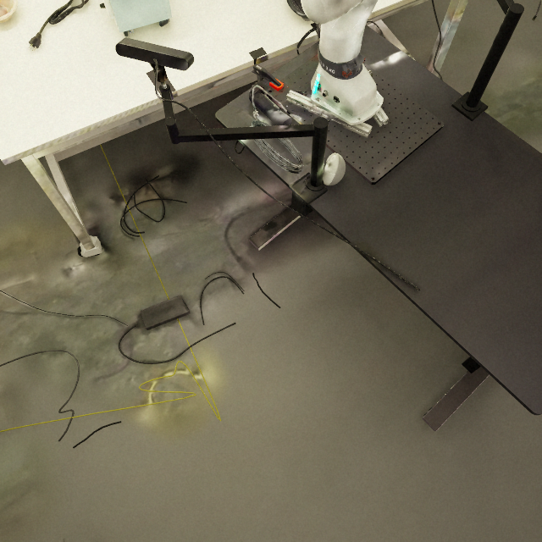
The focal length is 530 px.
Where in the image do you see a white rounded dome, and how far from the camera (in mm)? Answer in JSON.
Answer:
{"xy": [338, 166], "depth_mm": 1405}

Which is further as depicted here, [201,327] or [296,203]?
[201,327]

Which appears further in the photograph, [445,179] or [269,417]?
[269,417]

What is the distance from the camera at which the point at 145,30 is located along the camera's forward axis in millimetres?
1749

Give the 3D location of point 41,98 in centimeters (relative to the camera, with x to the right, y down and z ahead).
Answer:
(-70.9, -53.4, 163.6)

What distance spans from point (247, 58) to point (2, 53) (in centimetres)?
79.6

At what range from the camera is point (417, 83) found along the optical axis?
5.308 ft

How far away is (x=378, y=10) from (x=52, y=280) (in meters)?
1.649

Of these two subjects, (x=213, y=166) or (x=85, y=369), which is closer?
(x=85, y=369)

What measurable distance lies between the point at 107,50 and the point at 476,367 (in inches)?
66.10

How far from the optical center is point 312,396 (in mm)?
2043

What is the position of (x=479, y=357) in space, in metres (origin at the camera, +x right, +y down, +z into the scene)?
(0.505, 0.210, 1.278)

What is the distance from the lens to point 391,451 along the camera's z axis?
1.961 meters

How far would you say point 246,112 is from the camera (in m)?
1.589

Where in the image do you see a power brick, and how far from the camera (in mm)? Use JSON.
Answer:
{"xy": [155, 318], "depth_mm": 2139}

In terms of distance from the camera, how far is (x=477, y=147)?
1.519 m

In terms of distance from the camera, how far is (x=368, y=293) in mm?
2213

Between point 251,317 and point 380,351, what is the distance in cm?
53.7

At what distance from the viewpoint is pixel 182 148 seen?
2510 mm
